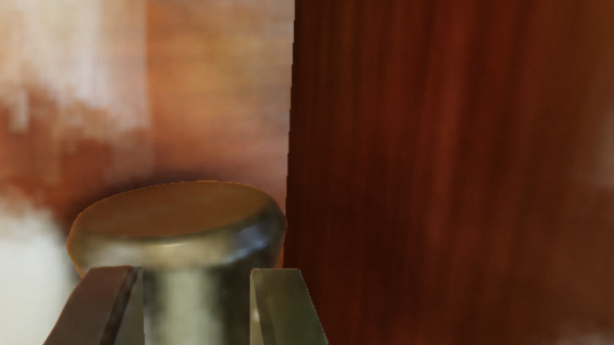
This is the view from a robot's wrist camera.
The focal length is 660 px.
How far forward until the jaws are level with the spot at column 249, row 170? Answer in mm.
48 mm
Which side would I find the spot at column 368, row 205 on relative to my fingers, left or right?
Right
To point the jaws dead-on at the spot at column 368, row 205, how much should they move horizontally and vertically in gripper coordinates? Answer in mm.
29 mm to the right and 11 mm up
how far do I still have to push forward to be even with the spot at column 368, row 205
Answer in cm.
3 cm
